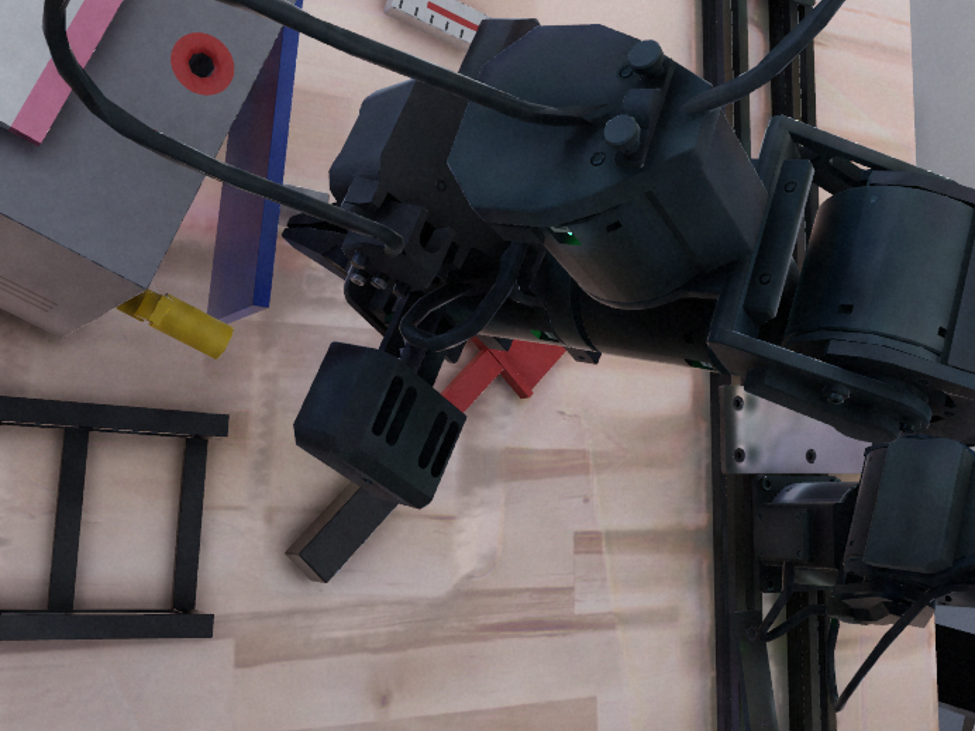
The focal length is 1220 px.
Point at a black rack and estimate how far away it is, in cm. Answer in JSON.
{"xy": [66, 414], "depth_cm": 50.0}
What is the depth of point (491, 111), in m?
0.343
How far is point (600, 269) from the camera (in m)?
0.349
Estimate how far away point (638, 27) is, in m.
0.715
